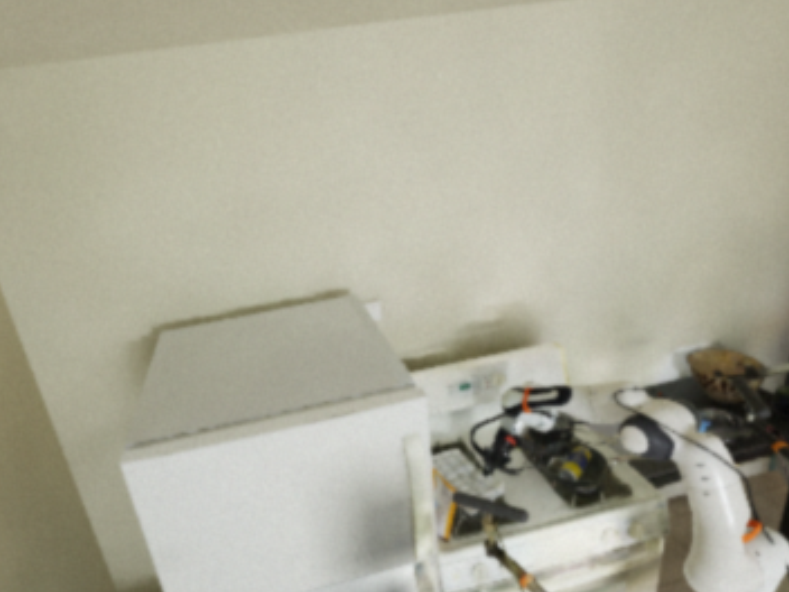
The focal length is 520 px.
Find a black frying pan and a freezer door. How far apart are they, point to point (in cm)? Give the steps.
Black frying pan: at (599, 465), depth ≈ 175.3 cm
Freezer door: at (207, 512), depth ≈ 122.7 cm
Difference in the image plane ≈ 119.7 cm
Depth difference = 175.3 − 122.7 = 52.6 cm
Total distance = √(difference in the image plane² + depth difference²) = √(119.7² + 52.6²) = 130.7 cm
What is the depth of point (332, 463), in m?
1.242
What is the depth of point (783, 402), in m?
2.149
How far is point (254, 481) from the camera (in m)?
1.220
